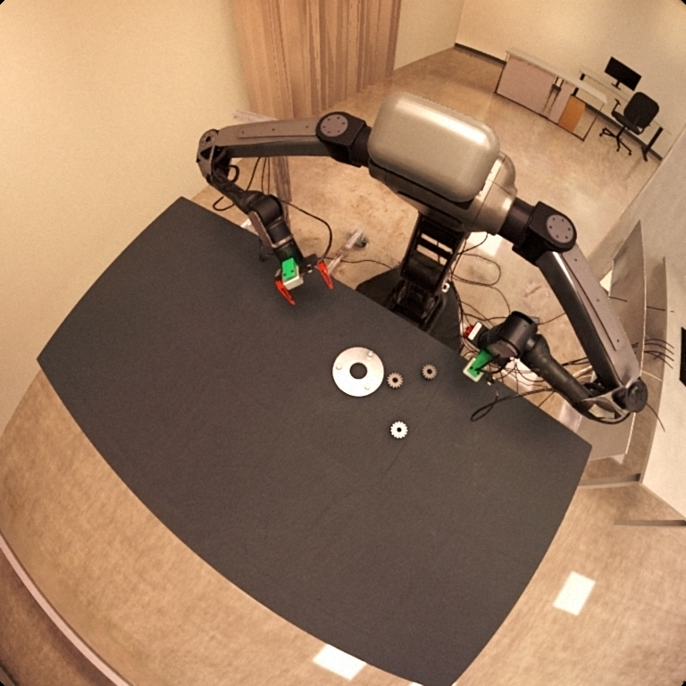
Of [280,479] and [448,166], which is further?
[280,479]

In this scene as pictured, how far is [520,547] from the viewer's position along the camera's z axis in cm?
71.2

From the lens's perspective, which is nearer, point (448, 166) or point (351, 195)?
point (448, 166)

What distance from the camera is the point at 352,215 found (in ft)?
7.54

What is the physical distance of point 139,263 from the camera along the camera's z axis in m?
1.04

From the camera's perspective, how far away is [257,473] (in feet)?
2.60

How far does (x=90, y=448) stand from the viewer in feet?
5.24

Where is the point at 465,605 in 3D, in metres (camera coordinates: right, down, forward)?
(0.329, 0.703, 0.653)

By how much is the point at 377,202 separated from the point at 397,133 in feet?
6.99

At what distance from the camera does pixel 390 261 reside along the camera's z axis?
214.3 centimetres

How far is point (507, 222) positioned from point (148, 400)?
101.7 cm

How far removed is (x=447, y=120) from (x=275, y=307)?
29.02 inches

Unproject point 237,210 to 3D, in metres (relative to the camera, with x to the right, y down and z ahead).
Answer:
(-0.810, -1.015, 2.317)

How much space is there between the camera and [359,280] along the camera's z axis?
207.9 cm

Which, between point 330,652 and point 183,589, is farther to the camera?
point 183,589

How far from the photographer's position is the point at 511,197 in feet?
1.70

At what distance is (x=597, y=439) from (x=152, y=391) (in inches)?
66.85
